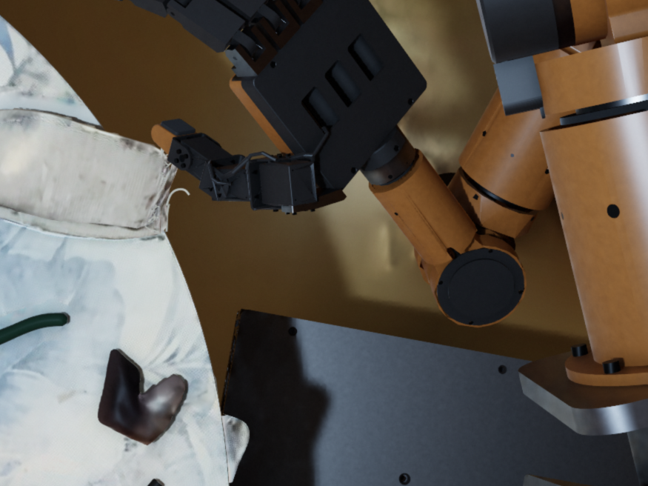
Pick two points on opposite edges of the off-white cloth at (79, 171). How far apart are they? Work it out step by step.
True size: about 9.9 cm
Opposite edges: (59, 235), (94, 126)
Apparent size = sqrt((94 - 59)^2 + (235 - 126)^2) = 114 px
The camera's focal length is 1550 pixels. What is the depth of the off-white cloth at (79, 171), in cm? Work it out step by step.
Distance = focal length * true size / apparent size = 1550 * 9.9 / 114 = 134.6 cm
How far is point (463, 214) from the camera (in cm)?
124.9
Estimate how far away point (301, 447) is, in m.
1.71
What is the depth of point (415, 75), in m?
1.23
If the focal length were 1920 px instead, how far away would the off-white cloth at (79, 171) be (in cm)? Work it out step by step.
Distance = focal length * true size / apparent size = 1920 * 9.9 / 114 = 166.7 cm
